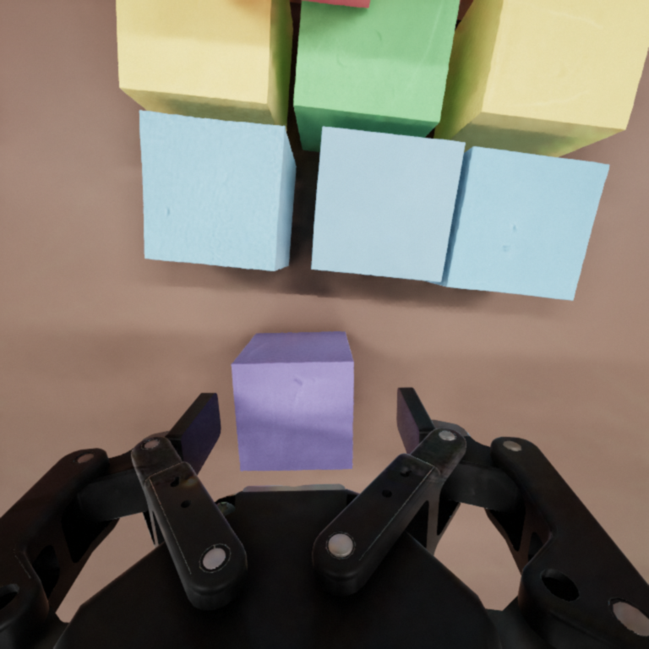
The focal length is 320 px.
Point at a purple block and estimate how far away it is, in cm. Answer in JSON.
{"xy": [314, 419], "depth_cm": 16.0}
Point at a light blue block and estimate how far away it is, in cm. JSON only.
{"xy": [220, 212], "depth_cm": 13.7}
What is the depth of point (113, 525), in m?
0.105
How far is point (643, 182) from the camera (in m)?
0.192
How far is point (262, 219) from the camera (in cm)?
13.8
